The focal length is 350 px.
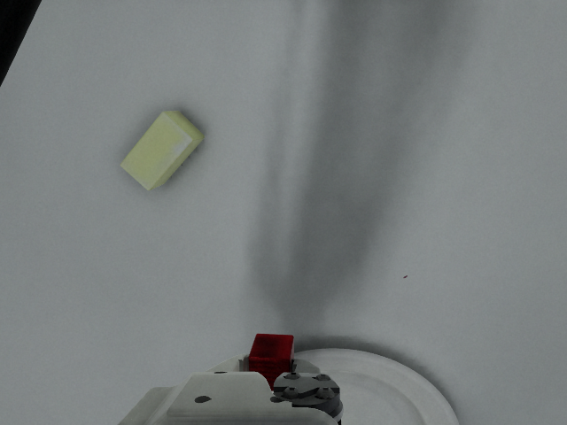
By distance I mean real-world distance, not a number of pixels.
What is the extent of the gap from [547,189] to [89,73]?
0.263 meters

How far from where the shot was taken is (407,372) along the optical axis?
0.217 m

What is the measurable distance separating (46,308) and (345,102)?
0.247m

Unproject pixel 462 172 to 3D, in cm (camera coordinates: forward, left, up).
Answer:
(18.9, -10.0, 2.2)

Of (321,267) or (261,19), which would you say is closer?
(261,19)

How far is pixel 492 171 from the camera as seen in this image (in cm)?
18.7

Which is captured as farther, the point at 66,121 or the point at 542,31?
the point at 66,121

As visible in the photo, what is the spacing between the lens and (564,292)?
0.202 metres

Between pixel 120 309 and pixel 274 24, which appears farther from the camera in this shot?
pixel 120 309

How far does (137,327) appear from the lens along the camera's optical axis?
0.822 feet

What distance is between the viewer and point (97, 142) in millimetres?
214

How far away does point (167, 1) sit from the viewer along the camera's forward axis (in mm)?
185

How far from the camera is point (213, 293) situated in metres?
0.234

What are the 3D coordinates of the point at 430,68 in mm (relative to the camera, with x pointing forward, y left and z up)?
(177, -76, 74)

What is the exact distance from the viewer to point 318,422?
0.087 m

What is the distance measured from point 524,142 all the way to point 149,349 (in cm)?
27.2

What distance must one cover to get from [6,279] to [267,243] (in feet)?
0.611
